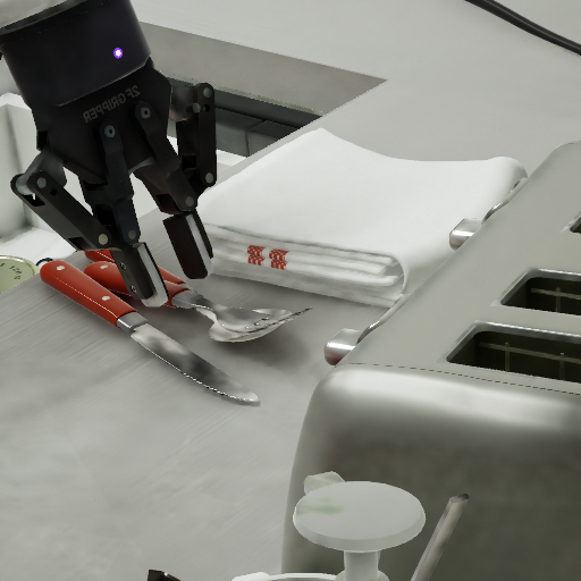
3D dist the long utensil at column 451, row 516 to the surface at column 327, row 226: 2 feet.
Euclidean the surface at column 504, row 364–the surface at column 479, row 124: 2 feet.
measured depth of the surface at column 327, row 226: 4 feet.
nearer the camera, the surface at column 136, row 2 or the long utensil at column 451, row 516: The long utensil at column 451, row 516.
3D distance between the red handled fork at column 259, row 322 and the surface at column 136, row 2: 2 feet.
